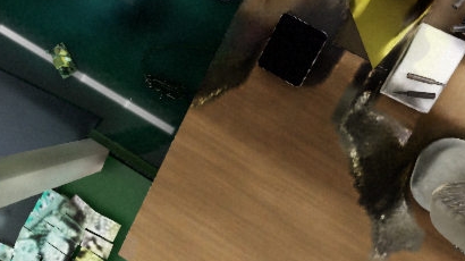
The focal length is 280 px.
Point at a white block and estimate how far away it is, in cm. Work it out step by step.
Location: (439, 50)
Endpoints: (401, 54), (447, 81)
Apparent span = √((447 − 401)² + (81 − 54)²) = 53 px
Real span ≈ 5.8 cm
Distance from the camera = focal length × real span / apparent span = 280 × 5.8 / 53 = 30.6 cm
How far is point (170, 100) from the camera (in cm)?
48.3
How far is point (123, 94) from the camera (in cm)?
49.8
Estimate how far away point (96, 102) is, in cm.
50.9
